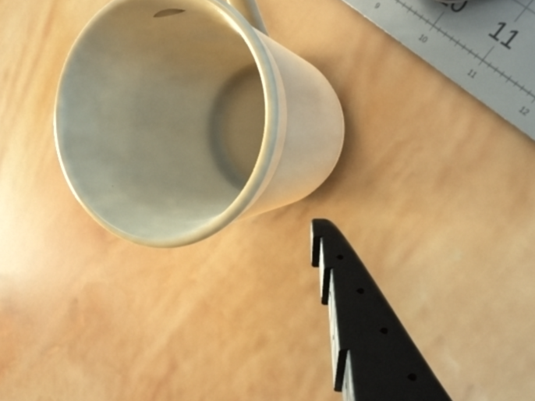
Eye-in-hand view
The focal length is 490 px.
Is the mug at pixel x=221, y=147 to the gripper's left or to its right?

left

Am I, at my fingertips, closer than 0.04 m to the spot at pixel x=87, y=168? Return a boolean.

false

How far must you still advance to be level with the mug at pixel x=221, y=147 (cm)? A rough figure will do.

10 cm

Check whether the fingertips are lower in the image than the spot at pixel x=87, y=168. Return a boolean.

true

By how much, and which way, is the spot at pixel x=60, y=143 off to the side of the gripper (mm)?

64 mm left

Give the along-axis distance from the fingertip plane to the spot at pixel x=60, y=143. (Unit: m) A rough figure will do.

0.04 m

